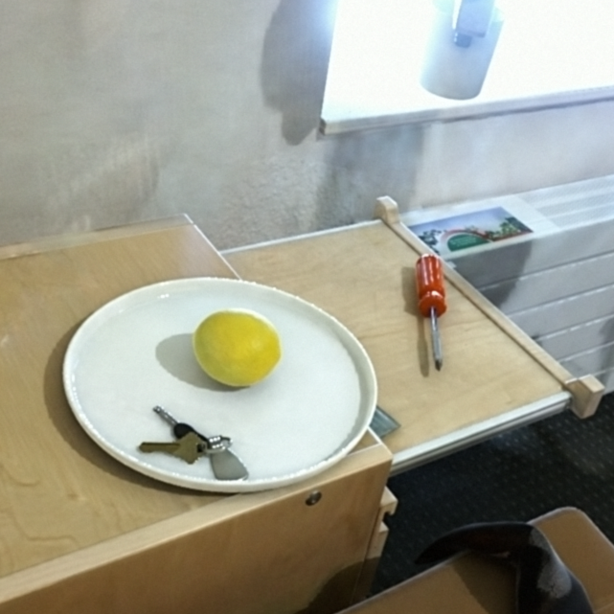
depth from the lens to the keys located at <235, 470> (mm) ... 699
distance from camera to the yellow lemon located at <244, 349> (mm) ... 747
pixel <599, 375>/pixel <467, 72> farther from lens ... pixel <599, 375>
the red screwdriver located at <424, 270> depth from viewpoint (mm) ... 1005
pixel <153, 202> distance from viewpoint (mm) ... 1093
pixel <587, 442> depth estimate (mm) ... 1903
